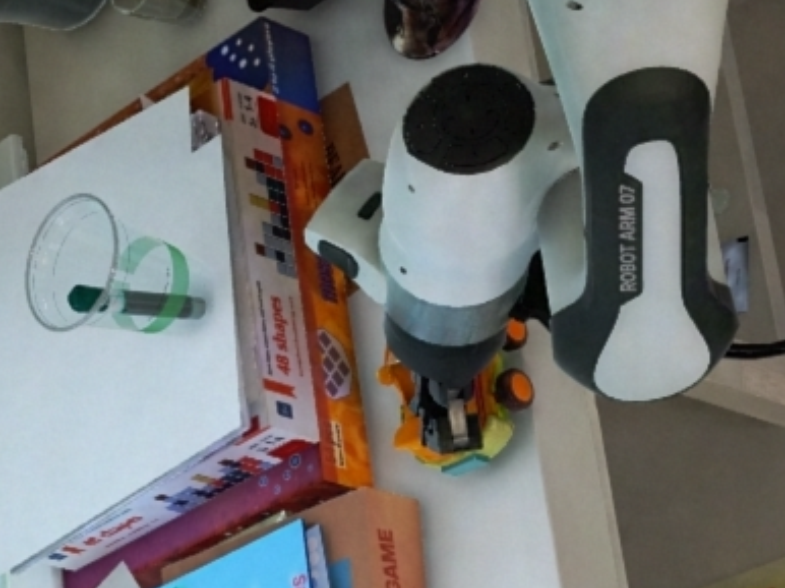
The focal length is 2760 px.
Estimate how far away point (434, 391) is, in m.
1.695
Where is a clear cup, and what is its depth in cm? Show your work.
Pixel: (78, 230)
Edge pixels: (26, 260), (209, 267)
Apparent span = sqrt((209 - 26)^2 + (267 - 260)^2) = 183 px
True span ≈ 12.6 cm
Distance = focal length * true span / apparent span = 2760 * 12.6 / 183 = 190.0 cm
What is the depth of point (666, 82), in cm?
131.9
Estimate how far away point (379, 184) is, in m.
1.629
